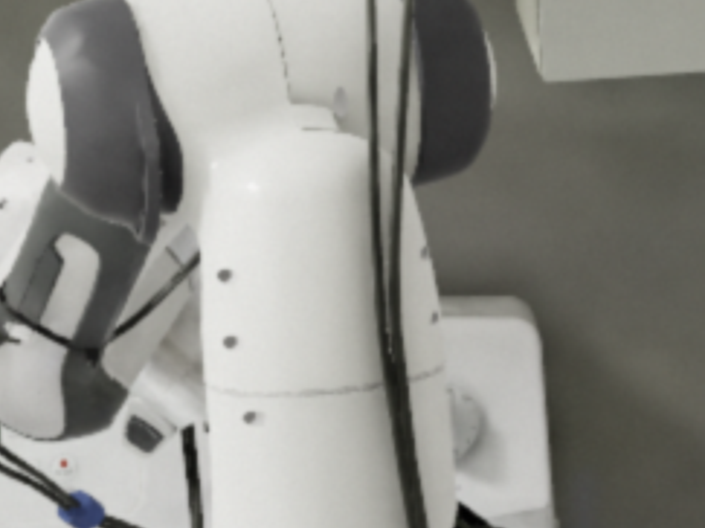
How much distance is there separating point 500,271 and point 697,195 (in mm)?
141

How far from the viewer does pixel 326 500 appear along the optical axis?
79.56 inches

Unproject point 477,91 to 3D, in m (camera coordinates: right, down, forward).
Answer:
(0.058, -0.080, 2.108)

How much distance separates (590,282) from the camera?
9.927 feet

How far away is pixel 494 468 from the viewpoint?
114.78 inches

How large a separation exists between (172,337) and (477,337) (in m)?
0.407

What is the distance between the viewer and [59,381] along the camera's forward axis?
242.4cm

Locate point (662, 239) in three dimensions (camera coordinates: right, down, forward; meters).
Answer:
(0.207, -0.016, 3.021)

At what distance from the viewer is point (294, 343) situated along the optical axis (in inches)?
79.28

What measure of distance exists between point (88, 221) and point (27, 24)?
0.707 meters

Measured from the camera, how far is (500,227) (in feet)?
9.900

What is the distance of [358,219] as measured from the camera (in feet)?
6.616

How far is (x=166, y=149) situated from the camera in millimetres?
2061

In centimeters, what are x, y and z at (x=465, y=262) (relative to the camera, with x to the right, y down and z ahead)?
(7.5, -0.1, 302.2)

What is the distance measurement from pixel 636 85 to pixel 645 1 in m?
0.335

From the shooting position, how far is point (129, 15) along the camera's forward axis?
2.081 metres
